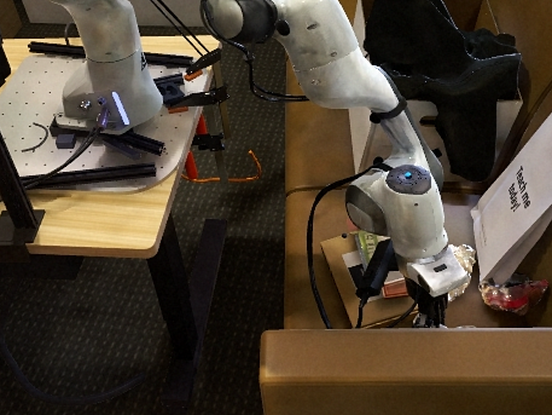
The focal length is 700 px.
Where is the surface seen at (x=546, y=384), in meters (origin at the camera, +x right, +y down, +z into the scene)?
(0.386, 0.252, 1.030)

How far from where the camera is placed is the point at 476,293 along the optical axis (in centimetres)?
144.1

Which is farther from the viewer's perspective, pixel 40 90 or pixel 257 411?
pixel 257 411

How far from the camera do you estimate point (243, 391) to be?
182.2cm

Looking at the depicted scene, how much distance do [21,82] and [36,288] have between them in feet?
2.499

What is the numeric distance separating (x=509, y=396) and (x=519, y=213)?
44.6cm

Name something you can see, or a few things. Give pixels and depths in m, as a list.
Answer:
- red plastic bag (512, 290): 1.385 m
- white sign (517, 195): 1.424 m

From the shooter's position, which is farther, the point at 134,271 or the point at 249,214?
the point at 249,214

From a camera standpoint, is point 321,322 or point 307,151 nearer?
point 321,322

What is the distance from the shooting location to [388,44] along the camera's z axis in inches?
59.55

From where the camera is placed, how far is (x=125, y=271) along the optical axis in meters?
2.132

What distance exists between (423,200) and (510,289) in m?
0.425

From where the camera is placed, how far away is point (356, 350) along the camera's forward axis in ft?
3.549

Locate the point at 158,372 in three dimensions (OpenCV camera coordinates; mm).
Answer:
(-314, 440, 1877)

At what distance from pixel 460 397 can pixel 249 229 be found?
1232 millimetres

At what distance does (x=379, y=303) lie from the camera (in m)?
1.387

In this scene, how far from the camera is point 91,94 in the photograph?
1.346 meters

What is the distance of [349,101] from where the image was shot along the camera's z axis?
3.600ft
